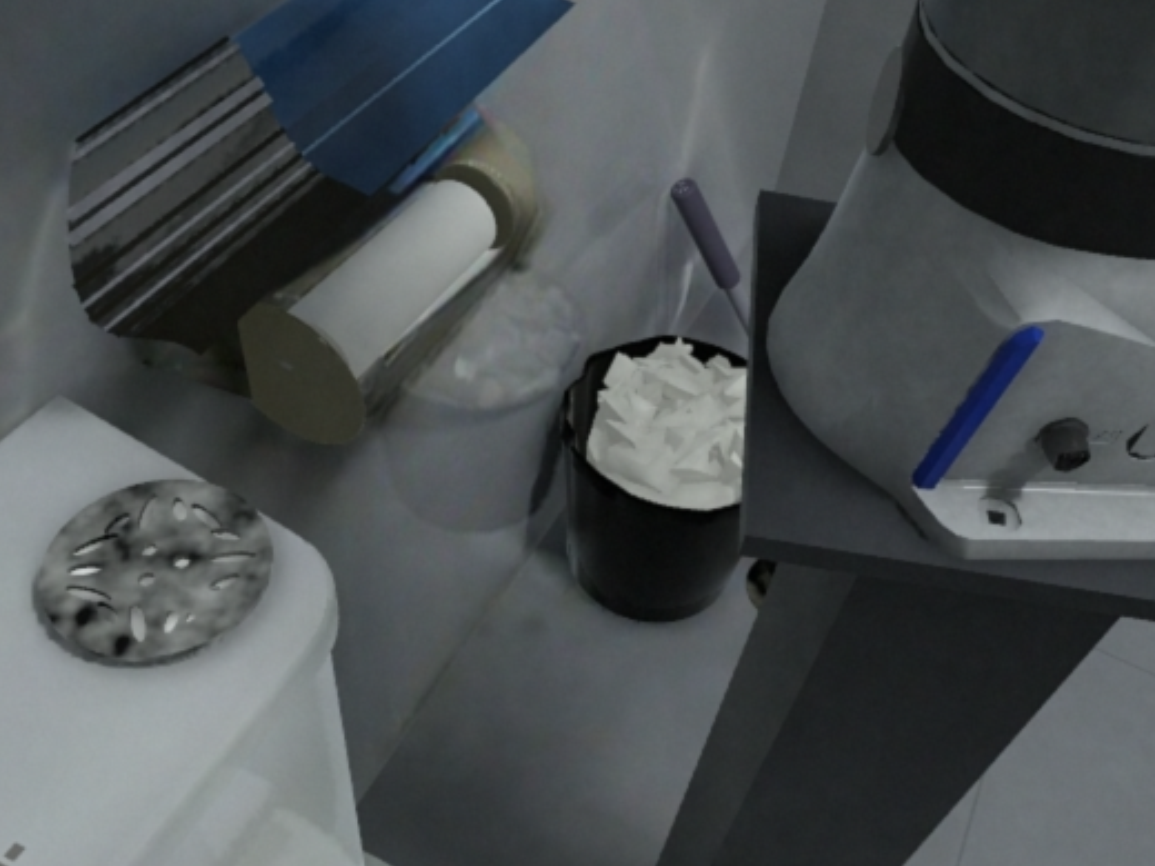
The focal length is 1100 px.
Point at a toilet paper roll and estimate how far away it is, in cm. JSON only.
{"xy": [460, 234], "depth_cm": 67.3}
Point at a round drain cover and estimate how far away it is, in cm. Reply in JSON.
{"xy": [158, 551], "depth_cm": 41.9}
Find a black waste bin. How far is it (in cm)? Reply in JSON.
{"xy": [665, 571], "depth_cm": 122.8}
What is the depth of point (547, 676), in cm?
127.5
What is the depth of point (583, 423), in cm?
128.7
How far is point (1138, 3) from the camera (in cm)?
27.2
